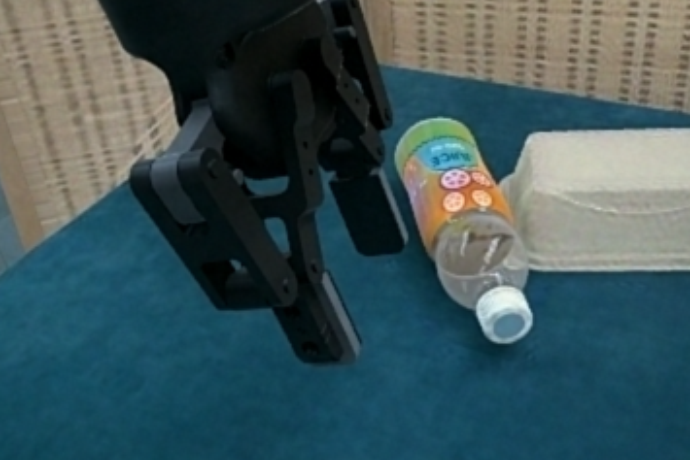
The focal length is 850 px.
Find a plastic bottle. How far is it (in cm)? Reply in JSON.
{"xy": [430, 169], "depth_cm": 58.1}
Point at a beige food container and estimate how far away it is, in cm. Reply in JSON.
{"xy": [619, 183], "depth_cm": 56.3}
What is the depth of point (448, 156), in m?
0.587
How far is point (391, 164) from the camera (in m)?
0.700
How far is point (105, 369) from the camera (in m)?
0.520
